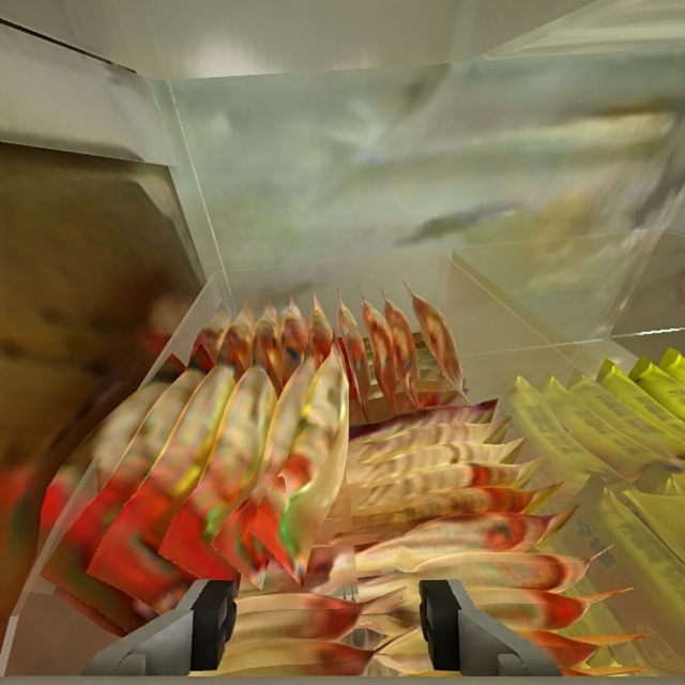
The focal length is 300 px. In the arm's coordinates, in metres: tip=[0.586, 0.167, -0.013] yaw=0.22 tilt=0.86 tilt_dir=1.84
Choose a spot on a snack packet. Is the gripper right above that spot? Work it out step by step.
Snack packet: pixel (245, 549)
Where the gripper would land: (334, 621)
Gap right in the picture ≈ -0.038 m
Gap up in the picture ≈ 0.018 m
Picture right, in the arm's axes = (cos(yaw), sin(yaw)) = (cos(0.22), sin(0.22)) = (0.976, 0.218)
Picture up, in the arm's axes = (-sin(yaw), cos(yaw)) = (-0.218, 0.976)
Move = gap right * picture right + gap up * picture up = -0.038 * (0.976, 0.218) + 0.018 * (-0.218, 0.976) = (-0.041, 0.009) m
Goal = tip + move = (0.586, 0.167) + (-0.041, 0.009) = (0.545, 0.176) m
Length of the move = sqrt((-0.041)^2 + 0.009^2) = 0.042 m
Lined up (within 0.02 m)? 0.042 >= 0.02, so no
